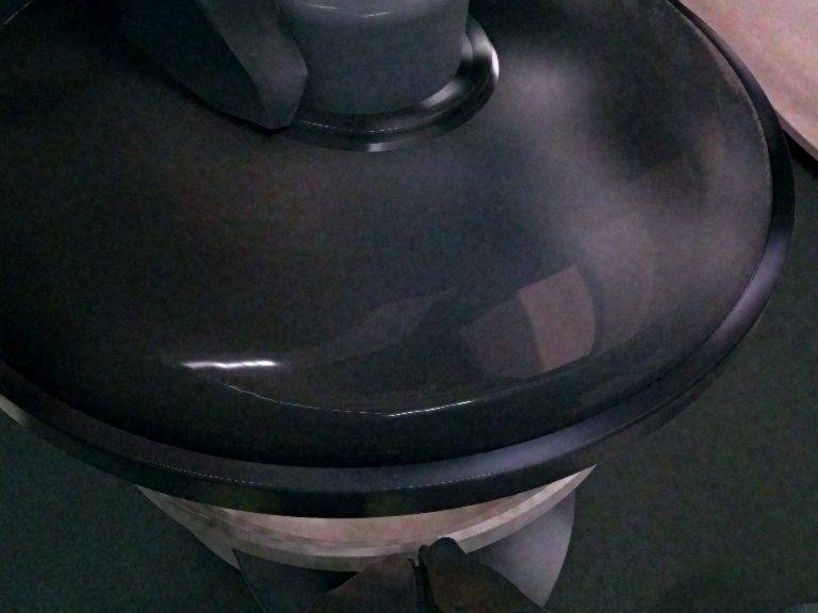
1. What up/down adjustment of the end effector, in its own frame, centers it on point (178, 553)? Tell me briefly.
Go 38 millimeters down.
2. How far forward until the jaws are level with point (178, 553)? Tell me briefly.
Something like 51 millimeters.
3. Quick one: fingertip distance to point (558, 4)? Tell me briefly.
It measures 87 millimeters.
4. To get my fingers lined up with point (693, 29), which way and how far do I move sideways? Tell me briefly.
39 millimeters right, roughly.
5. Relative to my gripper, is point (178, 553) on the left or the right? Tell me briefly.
For point (178, 553), it's left.
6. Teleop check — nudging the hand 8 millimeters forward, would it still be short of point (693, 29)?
yes
